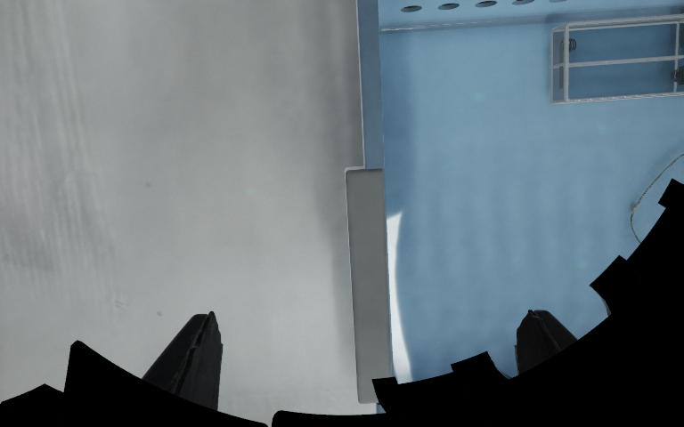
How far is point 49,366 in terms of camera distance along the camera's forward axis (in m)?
0.247

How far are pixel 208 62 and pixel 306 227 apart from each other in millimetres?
88

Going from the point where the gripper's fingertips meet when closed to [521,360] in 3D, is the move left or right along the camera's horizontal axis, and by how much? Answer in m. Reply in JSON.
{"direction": "right", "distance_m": 0.035}

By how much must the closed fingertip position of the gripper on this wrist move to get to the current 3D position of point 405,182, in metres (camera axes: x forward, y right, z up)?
(0.114, 0.023, 0.042)

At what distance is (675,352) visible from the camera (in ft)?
0.048

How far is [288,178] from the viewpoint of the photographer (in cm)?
23.2

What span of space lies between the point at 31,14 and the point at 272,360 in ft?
0.641

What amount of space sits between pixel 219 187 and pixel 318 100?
0.203 ft

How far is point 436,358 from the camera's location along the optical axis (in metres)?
0.246

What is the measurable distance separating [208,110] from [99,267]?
0.094 metres

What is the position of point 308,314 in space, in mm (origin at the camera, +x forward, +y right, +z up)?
(244, -17, -50)

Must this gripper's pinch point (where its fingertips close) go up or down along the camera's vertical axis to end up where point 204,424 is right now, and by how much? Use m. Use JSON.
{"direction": "up", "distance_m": 0.020}

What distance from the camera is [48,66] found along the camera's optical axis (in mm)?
222

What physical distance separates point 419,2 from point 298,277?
0.134 meters

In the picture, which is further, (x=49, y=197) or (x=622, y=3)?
(x=49, y=197)

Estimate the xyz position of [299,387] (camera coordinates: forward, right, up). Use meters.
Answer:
(0.250, -0.022, -0.089)

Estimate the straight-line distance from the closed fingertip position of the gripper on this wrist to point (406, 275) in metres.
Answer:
0.125

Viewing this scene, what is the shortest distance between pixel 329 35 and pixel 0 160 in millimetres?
164

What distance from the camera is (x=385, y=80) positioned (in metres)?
0.223

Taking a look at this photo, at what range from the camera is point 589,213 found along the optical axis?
0.769ft

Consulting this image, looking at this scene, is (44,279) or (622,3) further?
(44,279)

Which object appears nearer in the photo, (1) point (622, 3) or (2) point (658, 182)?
(1) point (622, 3)

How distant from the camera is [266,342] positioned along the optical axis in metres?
0.246

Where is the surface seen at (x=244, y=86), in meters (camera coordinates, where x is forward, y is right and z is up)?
(0.225, -0.045, 0.058)

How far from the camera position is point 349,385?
25.1 cm
